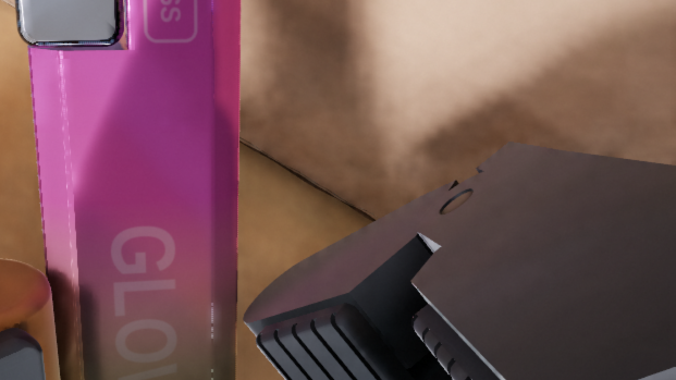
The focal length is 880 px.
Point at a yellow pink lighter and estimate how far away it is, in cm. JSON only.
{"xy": [149, 204], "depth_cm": 10.0}
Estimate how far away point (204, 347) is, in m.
0.109
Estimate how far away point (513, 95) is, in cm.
14.9
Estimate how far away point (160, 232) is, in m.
0.102
